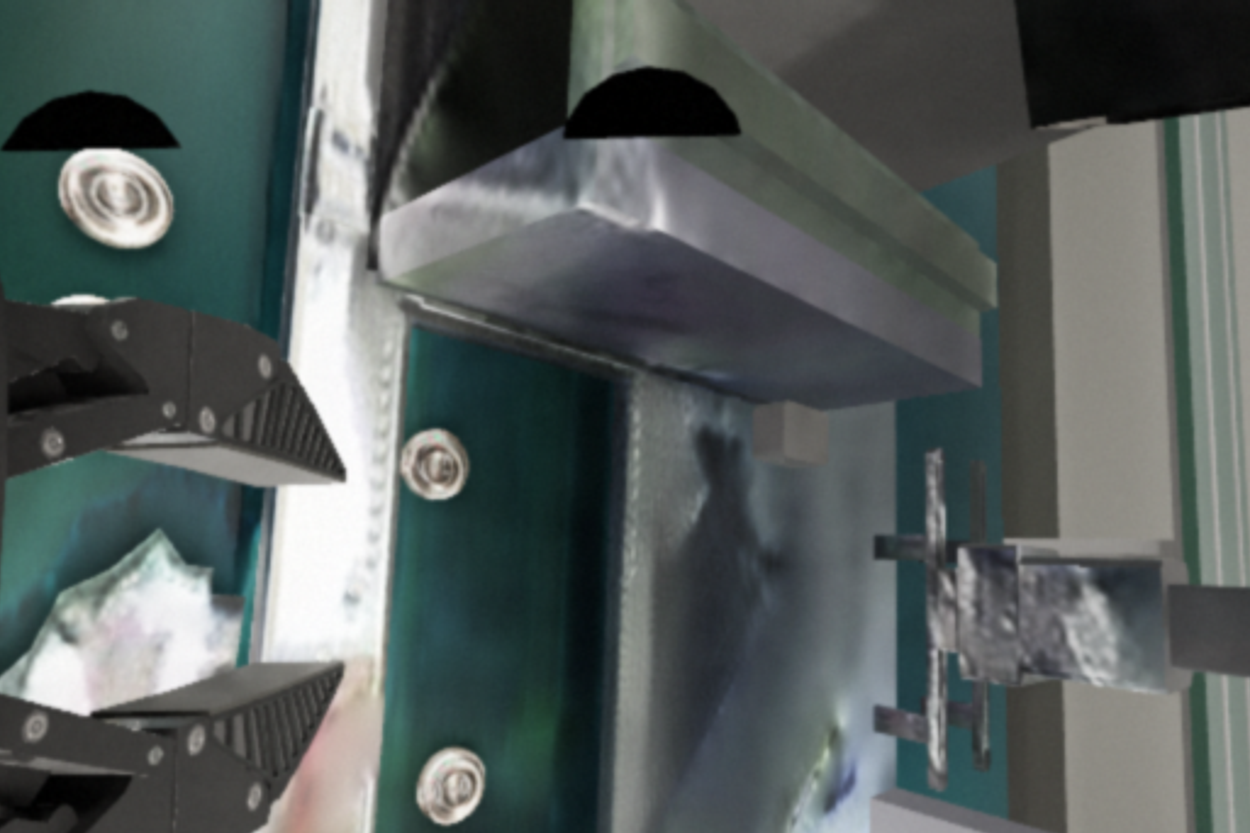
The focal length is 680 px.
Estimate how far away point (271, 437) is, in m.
0.161
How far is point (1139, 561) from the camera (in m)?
0.345
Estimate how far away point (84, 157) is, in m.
0.245
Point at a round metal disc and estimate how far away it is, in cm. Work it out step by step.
Pixel: (447, 795)
Endpoints: (450, 748), (450, 822)
Apparent span = 822 − 748 = 74 px
Physical span ≈ 3.6 cm
Distance = focal length × physical span ÷ apparent span = 680 × 3.6 ÷ 74 = 33.1 cm
